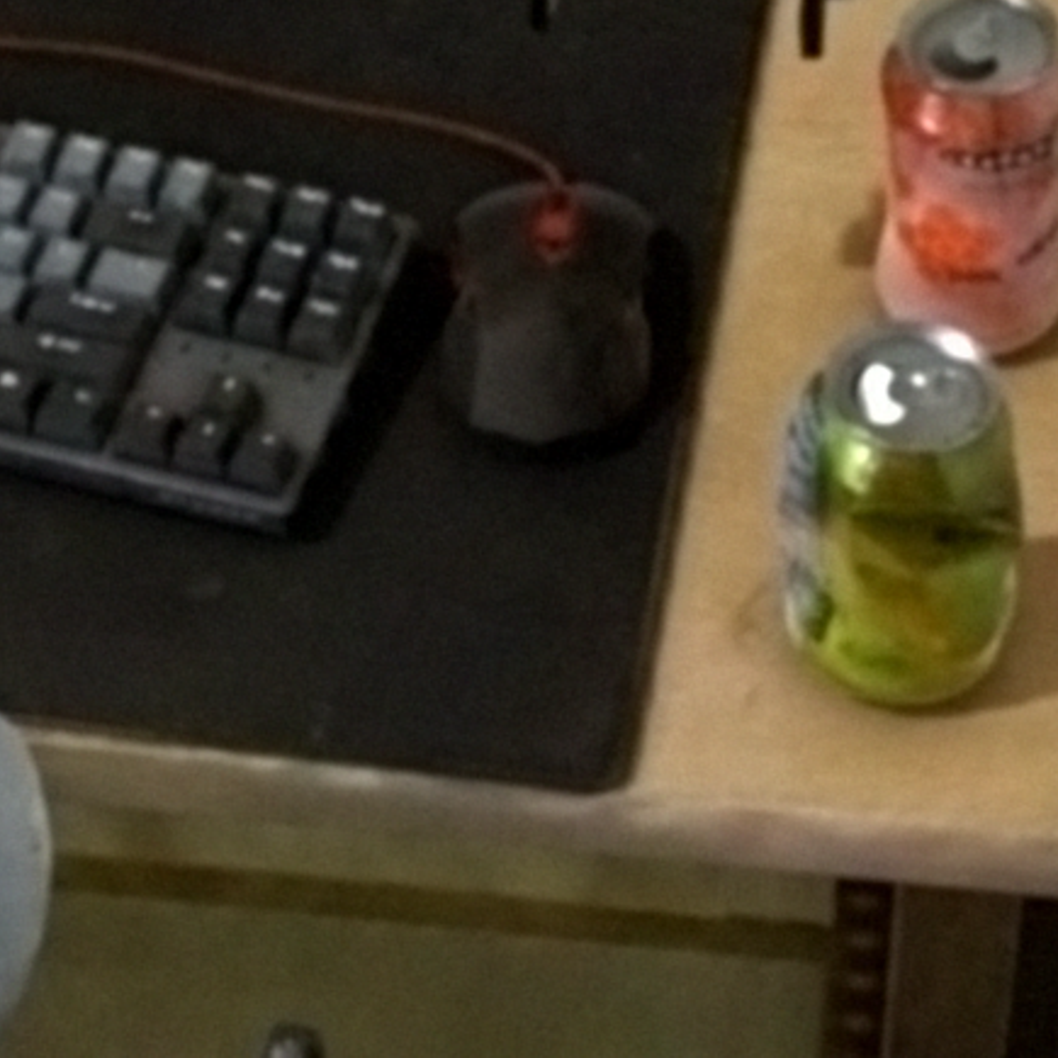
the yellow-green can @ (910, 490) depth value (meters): 1.41
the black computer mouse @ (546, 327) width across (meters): 0.07
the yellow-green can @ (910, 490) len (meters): 0.12
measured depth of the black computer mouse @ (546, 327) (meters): 1.54
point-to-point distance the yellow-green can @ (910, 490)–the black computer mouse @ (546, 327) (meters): 0.18
